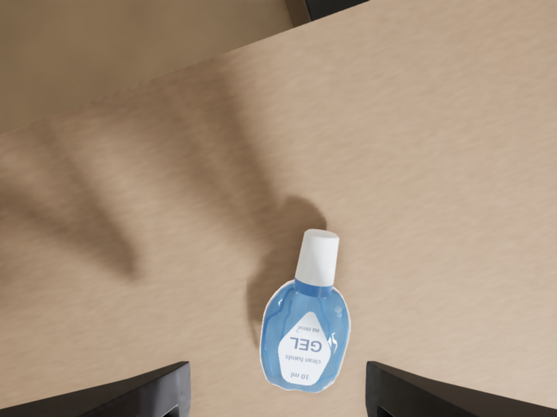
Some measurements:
### Where does the blue hand sanitizer bottle at <310, 364> sit, left or right, with respect to the gripper? Reply in plain English.
The blue hand sanitizer bottle at <310, 364>? right.

### Determine the lateral and vertical displacement of the end effector required to align it with the point at <299, 335> in the gripper frame. Reply in plain English.
0.3 inches to the right and 0.4 inches up in the end effector's frame.

### lateral offset of the point at <315, 257> from the gripper fingers? Reply in plain English.
From here, 0.5 inches to the right.

